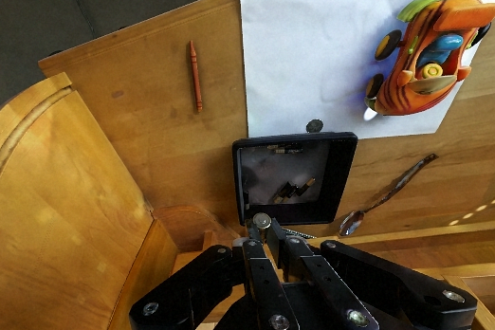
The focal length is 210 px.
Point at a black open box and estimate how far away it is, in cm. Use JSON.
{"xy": [249, 156], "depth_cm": 35.5}
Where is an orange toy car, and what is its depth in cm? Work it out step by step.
Pixel: (424, 41)
Opposite edges: (387, 33), (469, 72)
Span in pixels = √((469 − 387)² + (72 − 33)²) = 91 px
True span ≈ 9.4 cm
Distance = focal length × true span ÷ span in pixels = 210 × 9.4 ÷ 91 = 21.7 cm
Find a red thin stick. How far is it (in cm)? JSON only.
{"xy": [194, 64], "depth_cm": 27.5}
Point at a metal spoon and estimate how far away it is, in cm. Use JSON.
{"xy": [344, 229], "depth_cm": 43.9}
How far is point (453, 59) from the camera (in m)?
0.229
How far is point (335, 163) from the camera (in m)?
0.334
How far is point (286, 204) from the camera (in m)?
0.417
